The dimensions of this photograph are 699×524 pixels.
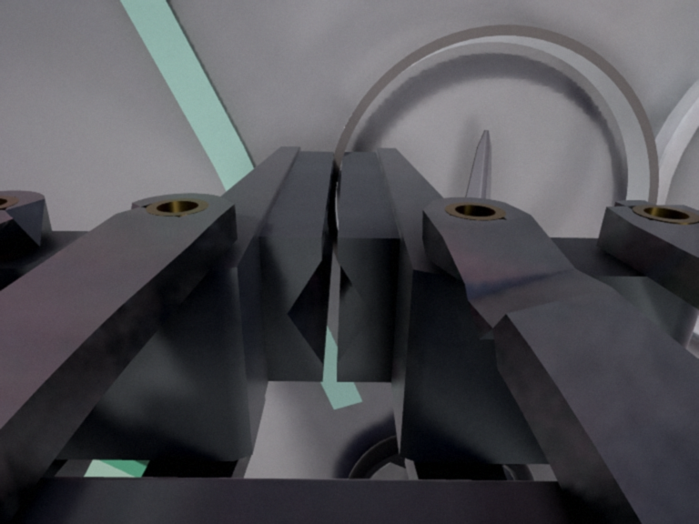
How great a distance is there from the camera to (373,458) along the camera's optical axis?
5.84 inches

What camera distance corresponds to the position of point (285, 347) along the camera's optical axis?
0.06 metres

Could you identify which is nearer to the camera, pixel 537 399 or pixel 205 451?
pixel 537 399

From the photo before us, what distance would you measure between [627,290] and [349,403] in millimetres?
110

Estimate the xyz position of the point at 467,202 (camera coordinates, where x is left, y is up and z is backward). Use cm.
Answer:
(-1.2, 0.6, -5.1)

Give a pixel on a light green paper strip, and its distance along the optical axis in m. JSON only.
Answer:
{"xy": [172, 45], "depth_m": 0.110}

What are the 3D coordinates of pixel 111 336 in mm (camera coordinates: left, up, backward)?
(14, -4, -29)

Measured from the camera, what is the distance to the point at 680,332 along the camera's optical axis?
4.8 cm

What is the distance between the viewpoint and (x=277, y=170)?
3.40 inches

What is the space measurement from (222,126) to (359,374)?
0.08 meters

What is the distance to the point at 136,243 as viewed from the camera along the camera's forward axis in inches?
1.54

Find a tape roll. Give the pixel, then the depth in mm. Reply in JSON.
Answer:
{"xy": [643, 141], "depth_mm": 104}

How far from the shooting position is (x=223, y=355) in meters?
0.05

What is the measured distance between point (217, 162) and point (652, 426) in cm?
11.4

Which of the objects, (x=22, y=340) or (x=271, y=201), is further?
(x=271, y=201)

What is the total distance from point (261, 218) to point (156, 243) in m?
0.02

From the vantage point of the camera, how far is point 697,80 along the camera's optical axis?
0.12m

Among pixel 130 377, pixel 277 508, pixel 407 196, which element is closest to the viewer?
pixel 277 508

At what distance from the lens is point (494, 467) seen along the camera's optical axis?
5.5cm
